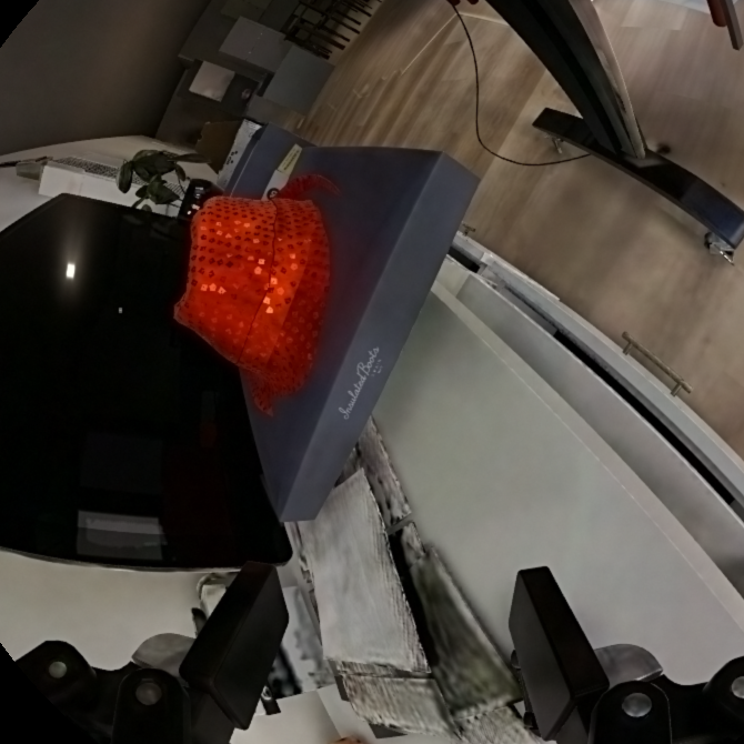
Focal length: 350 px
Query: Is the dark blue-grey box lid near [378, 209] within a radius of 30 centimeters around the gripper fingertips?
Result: yes
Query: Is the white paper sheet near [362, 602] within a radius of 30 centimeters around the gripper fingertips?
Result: yes
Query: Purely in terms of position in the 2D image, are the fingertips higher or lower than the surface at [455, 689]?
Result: higher
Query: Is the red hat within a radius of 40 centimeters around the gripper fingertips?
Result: yes
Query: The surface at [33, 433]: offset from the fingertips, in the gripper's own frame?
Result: 36.0 centimeters to the left, 3.3 centimeters down and 11.1 centimeters forward
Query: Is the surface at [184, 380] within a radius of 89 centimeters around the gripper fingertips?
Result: yes
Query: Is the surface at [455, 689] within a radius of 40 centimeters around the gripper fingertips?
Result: yes
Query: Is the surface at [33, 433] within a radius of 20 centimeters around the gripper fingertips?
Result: no
